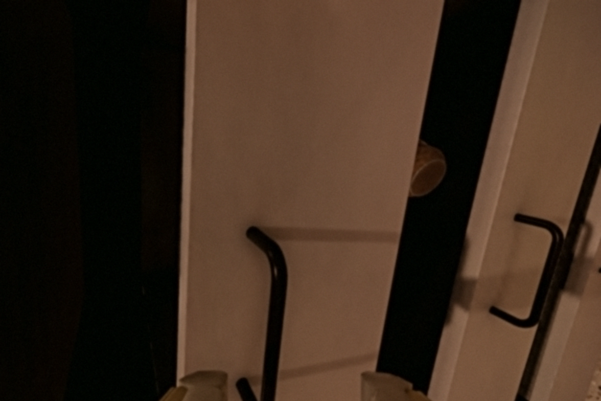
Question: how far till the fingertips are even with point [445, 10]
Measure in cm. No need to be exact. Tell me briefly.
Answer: Approximately 23 cm.

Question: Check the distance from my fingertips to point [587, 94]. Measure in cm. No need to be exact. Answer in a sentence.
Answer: Point [587, 94] is 35 cm away.

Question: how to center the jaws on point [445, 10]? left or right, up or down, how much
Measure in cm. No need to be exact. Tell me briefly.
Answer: About 18 cm to the right and 27 cm up.

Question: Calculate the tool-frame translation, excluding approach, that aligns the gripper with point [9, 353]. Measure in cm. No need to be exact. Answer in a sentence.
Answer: The sideways and vertical offset from the gripper's axis to point [9, 353] is 19 cm to the left and 4 cm down.

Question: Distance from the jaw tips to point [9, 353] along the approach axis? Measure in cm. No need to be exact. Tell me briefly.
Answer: Around 10 cm forward.

